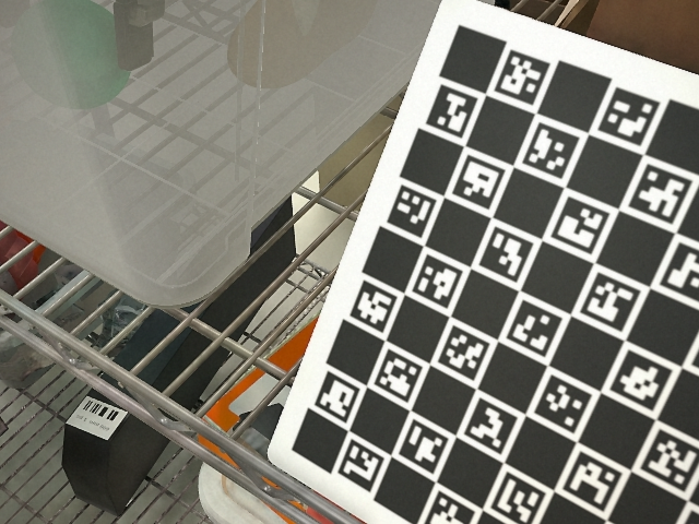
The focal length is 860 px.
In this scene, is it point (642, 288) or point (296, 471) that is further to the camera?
point (296, 471)

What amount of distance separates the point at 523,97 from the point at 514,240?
51 mm

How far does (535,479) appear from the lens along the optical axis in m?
0.308

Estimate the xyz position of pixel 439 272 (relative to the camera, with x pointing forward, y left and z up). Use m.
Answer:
(0.322, -0.034, -0.004)

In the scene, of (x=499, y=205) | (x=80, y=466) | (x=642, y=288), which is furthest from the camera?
(x=80, y=466)

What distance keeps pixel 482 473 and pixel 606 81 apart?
14.7 cm

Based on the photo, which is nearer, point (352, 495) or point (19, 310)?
point (352, 495)

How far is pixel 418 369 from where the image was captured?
327 millimetres

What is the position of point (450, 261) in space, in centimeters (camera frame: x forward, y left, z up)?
(32.0, -3.8, 0.0)

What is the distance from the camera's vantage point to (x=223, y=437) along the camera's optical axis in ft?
1.190

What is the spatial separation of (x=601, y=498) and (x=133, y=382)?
0.203 m

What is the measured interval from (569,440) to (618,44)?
0.454 ft

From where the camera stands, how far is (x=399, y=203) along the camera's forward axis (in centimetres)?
32.8

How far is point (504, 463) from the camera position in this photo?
313 mm

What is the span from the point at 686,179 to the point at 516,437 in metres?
0.108

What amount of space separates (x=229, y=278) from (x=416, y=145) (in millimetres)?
145

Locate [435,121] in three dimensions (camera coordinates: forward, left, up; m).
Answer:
(0.320, -0.032, 0.052)

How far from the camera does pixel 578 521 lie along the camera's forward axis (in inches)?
11.90

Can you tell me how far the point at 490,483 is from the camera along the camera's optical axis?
316 mm

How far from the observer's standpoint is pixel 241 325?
44.39 inches

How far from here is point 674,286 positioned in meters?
0.285

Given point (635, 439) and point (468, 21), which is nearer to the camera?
point (635, 439)

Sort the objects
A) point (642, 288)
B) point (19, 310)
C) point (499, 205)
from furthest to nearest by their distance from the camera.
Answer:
point (19, 310), point (499, 205), point (642, 288)
